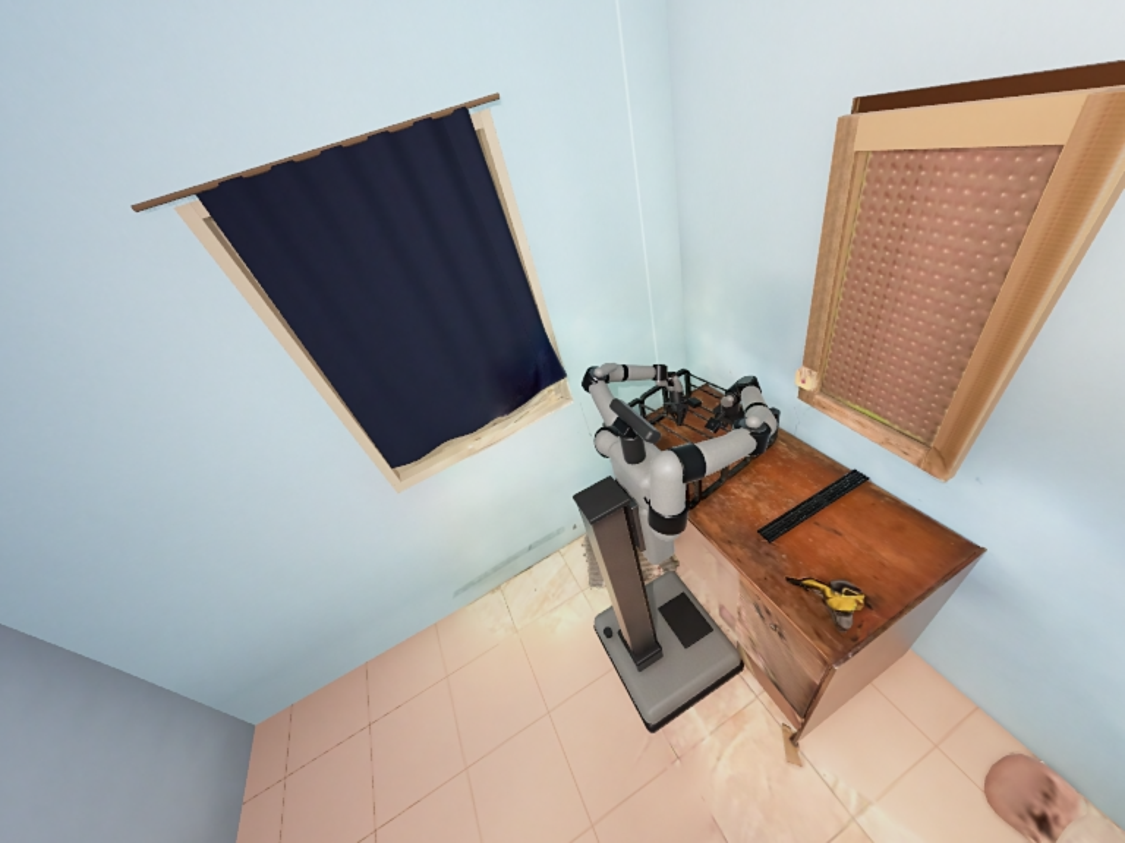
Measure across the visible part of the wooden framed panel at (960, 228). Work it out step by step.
Real span ≈ 56.5 cm
Opposite edges: (832, 153), (1063, 289)
Span in the image = √((1063 - 832)² + (289 - 153)²) = 268 px
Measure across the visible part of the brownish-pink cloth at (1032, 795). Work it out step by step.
Real span ≈ 23.7 cm
Opposite edges: (1006, 822), (1056, 772)
Span in the image = √((1056 - 1006)² + (822 - 772)²) = 71 px
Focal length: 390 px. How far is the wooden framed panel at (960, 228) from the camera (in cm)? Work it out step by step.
Depth = focal length × real span / span in the image = 390 × 56.5 / 268 = 82.2 cm
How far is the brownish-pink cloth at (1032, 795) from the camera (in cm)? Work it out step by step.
Depth = focal length × real span / span in the image = 390 × 23.7 / 71 = 130.2 cm
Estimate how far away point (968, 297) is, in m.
0.90
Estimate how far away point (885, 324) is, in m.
1.10
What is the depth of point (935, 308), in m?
0.97
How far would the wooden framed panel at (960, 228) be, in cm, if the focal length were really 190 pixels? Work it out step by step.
Depth = focal length × real span / span in the image = 190 × 56.5 / 268 = 40.1 cm
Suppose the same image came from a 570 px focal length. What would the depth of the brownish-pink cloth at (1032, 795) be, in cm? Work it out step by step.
Depth = focal length × real span / span in the image = 570 × 23.7 / 71 = 190.3 cm
